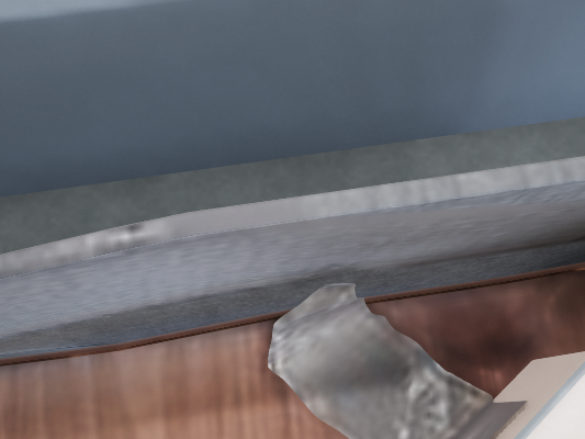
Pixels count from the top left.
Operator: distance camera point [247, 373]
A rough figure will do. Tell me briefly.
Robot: About 31 cm from the camera.
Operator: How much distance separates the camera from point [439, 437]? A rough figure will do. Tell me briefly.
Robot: Roughly 30 cm from the viewpoint.
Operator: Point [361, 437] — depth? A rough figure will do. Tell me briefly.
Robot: I'd say 30 cm.
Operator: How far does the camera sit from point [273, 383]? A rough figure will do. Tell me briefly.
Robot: Roughly 31 cm from the viewpoint.
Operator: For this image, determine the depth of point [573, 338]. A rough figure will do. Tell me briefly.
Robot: Point [573, 338] sits about 32 cm away.
